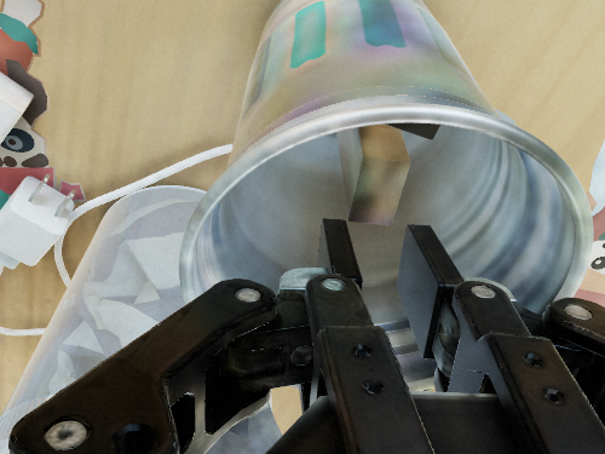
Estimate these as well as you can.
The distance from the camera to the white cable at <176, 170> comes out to 252mm.
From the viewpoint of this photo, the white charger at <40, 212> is 254mm away.
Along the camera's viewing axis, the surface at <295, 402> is 396mm out.
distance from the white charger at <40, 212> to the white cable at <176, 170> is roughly 65mm
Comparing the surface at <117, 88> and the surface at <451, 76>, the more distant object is the surface at <117, 88>.
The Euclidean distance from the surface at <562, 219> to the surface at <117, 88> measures 178mm.
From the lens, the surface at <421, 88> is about 123mm away.
